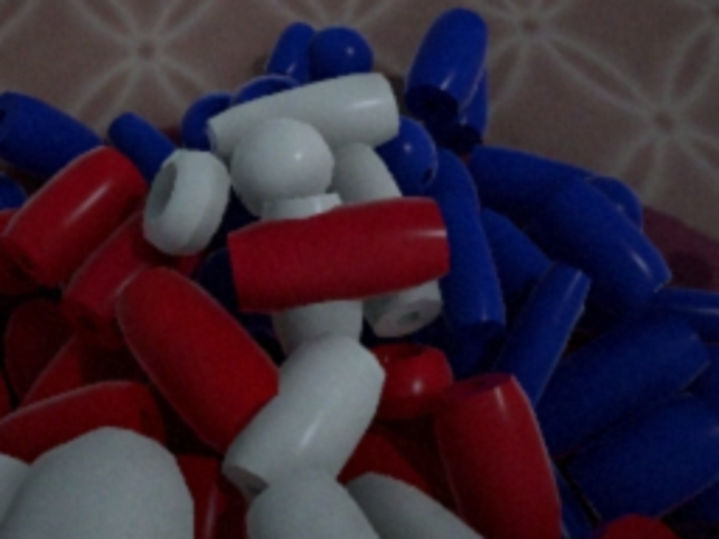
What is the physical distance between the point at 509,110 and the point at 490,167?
1.17 inches

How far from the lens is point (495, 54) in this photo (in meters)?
0.22

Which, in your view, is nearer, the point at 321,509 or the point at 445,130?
the point at 321,509

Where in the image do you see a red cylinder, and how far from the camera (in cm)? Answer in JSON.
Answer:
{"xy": [476, 439], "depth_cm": 13.4}

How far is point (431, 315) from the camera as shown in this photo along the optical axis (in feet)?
0.50

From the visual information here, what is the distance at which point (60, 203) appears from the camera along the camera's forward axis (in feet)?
0.49

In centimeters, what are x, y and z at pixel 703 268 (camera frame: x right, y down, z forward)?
(6.9, -0.1, 19.7)

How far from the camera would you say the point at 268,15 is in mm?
226

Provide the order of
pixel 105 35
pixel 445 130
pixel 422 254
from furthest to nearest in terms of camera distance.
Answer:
pixel 105 35, pixel 445 130, pixel 422 254

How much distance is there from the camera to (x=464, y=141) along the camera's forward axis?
0.20 metres

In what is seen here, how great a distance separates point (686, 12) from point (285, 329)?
14.9cm

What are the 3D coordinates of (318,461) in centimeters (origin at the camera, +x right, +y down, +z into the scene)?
(-0.5, 2.5, 12.3)

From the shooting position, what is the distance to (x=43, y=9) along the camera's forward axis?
0.22 m

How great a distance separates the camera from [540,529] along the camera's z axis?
0.443 feet

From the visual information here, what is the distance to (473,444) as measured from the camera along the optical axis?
0.440 feet

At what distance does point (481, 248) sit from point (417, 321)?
0.051ft

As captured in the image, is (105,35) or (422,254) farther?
(105,35)

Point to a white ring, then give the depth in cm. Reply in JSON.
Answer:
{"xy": [183, 225], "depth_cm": 14.0}

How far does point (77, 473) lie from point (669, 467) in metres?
0.09
